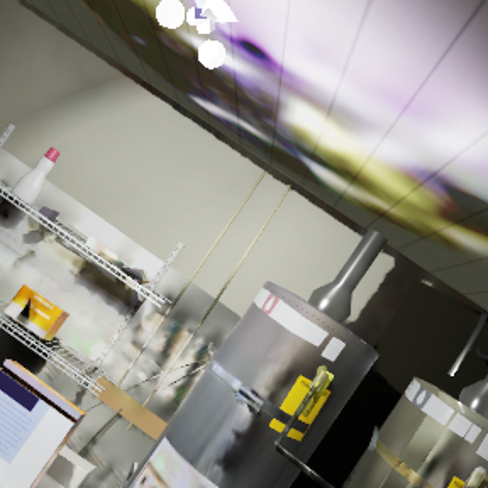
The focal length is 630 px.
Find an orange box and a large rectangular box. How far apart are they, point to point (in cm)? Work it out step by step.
Orange box: pixel (43, 322), depth ≈ 225.2 cm
Large rectangular box: pixel (21, 424), depth ≈ 182.7 cm
Offset in the image plane ≈ 25.0 cm
Depth offset = 225.2 - 182.7 = 42.5 cm
Total distance = √(offset in the image plane² + depth offset²) = √(25.0² + 42.5²) = 49.3 cm
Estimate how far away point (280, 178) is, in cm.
259.4
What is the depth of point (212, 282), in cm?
255.8
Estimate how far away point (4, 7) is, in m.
2.657
